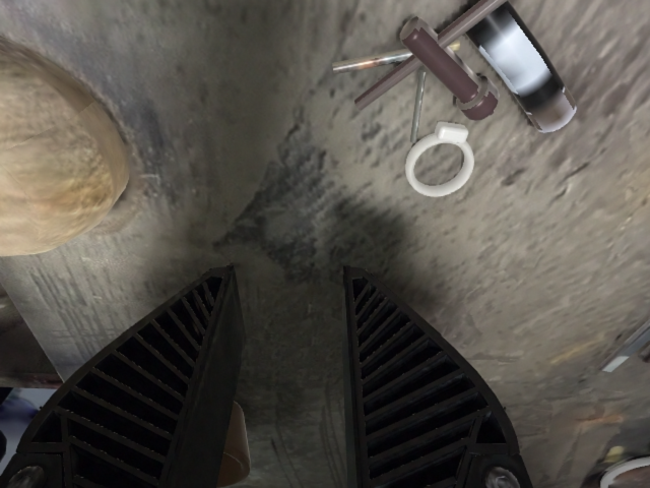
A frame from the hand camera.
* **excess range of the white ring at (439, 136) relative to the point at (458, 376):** 4.9cm
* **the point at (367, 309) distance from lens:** 7.7cm
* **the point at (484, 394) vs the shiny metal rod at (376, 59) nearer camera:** The point at (484, 394)
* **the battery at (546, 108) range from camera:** 10.4cm
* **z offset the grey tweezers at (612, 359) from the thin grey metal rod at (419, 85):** 8.2cm
